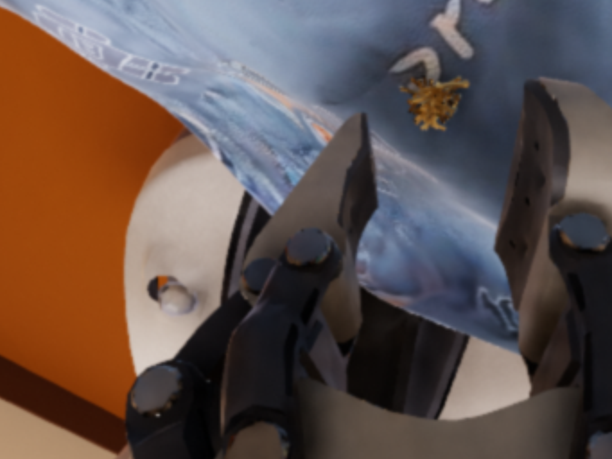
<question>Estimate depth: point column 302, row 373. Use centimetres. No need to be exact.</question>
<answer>Depth: 8 cm.</answer>
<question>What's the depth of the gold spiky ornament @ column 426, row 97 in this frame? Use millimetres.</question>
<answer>Approximately 140 mm.</answer>
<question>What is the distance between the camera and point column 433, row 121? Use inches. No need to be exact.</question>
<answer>Approximately 6 in.</answer>
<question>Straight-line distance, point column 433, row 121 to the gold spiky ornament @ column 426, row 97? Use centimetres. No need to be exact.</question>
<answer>Close to 1 cm.</answer>
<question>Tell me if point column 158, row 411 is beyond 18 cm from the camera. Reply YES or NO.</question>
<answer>NO</answer>
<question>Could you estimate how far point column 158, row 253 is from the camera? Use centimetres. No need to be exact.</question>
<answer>Roughly 61 cm.</answer>
